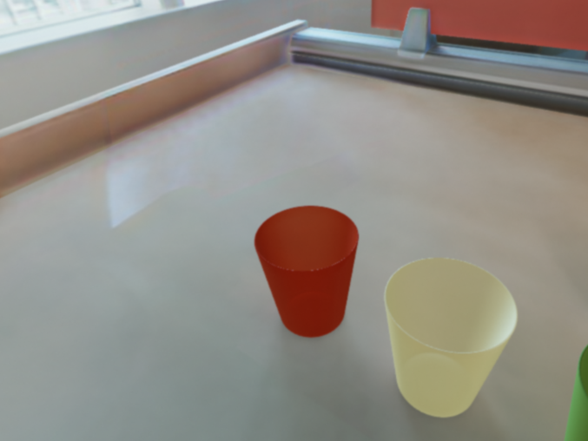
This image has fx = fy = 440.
the red cup at (304, 236), width
Tell me briefly.
6.8cm
How much does the red cup at (304, 236) measure along its longest side? Tell me briefly.
10.0cm end to end.
So how far away from us is the pale yellow cup at (452, 297) in this picture? Tell me briefly.
Around 30.9cm.
Taking depth into account, what's the distance between the pale yellow cup at (452, 297) and the red cup at (304, 236)? Tell me briefly.
approx 12.6cm
